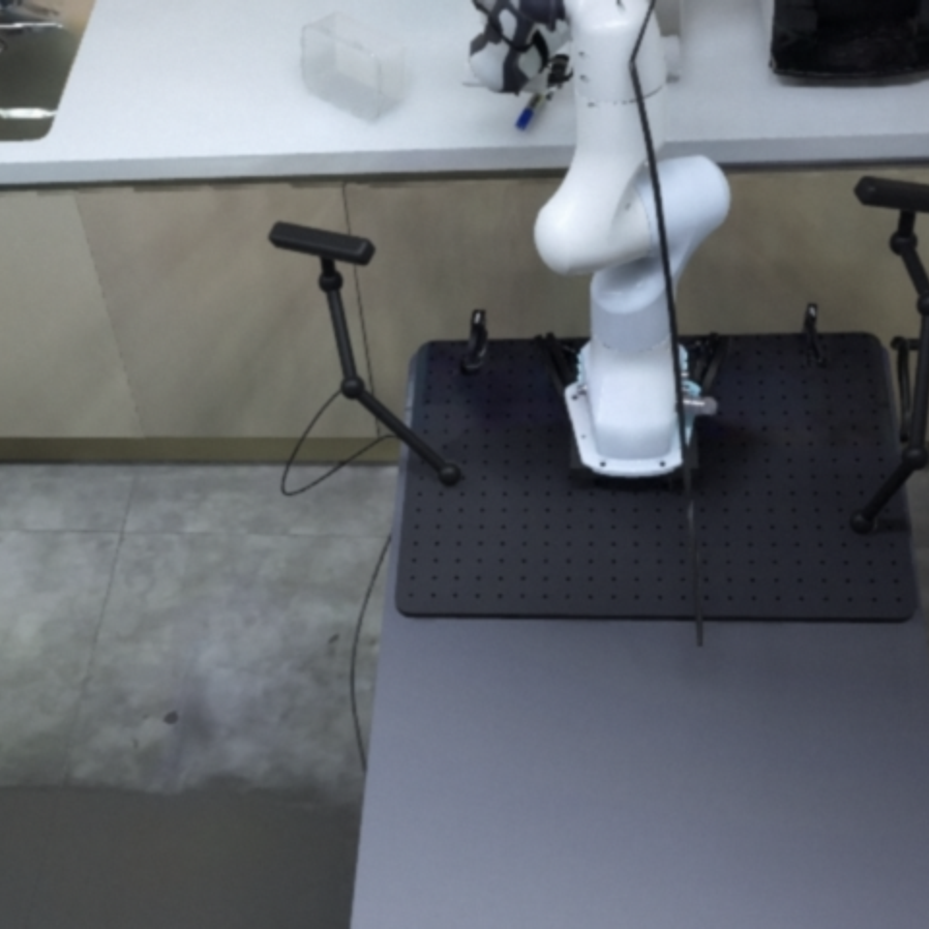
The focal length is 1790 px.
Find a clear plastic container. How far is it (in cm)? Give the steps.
Location: (360, 82)
Opposite edges: (300, 39), (404, 91)
Span in the image = √((404 − 300)² + (91 − 39)²) = 116 px
True span ≈ 19.5 cm
Distance from the camera = focal length × true span ÷ span in the image = 1790 × 19.5 ÷ 116 = 300.9 cm
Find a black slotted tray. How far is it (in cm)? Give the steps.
Location: (844, 53)
Opposite edges: (819, 46), (909, 40)
Span in the image = √((909 − 819)² + (46 − 40)²) = 90 px
True span ≈ 13.7 cm
Distance from the camera = focal length × true span ÷ span in the image = 1790 × 13.7 ÷ 90 = 272.5 cm
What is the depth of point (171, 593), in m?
3.44
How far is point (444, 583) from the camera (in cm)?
243.2
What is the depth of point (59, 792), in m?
3.18
